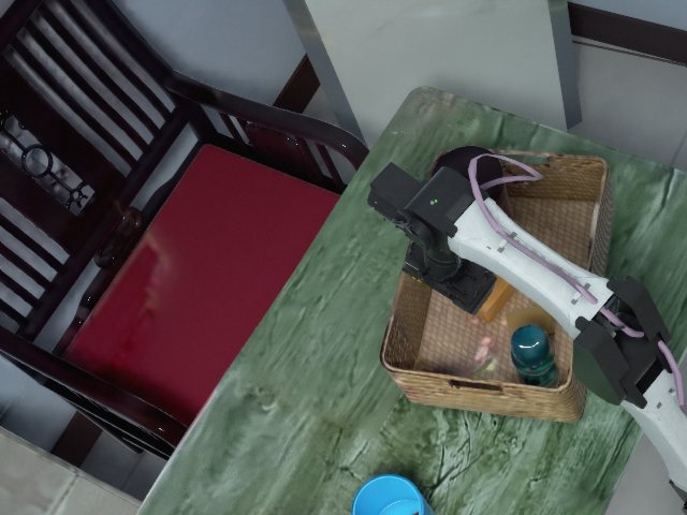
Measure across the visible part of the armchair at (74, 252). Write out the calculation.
Real span ~ 63.9 cm
Opposite edges: (5, 359), (190, 77)
Span in the image = sqrt((190 - 5)**2 + (359 - 77)**2) = 337 px
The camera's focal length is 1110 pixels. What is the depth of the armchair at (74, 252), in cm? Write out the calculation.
Distance = focal length * real span / span in the image = 1110 * 63.9 / 337 = 210.5 cm
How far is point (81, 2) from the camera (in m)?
2.086
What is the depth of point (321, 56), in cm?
217.6
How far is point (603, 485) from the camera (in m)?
1.485
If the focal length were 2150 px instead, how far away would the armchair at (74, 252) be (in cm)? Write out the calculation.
Distance = focal length * real span / span in the image = 2150 * 63.9 / 337 = 407.7 cm
